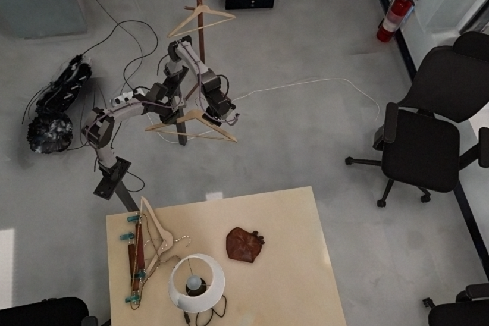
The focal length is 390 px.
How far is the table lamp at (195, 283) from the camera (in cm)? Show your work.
Physical size: about 21.3 cm
Edge pixels: (168, 283), (224, 283)
Size in the image = 224 - 168 = 56 px
Distance from the camera = focal length * physical size / size in the image = 390 * 21.3 / 56 = 148.3 cm
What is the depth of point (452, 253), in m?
2.673
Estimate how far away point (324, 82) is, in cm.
309.3
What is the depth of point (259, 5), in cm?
322.7
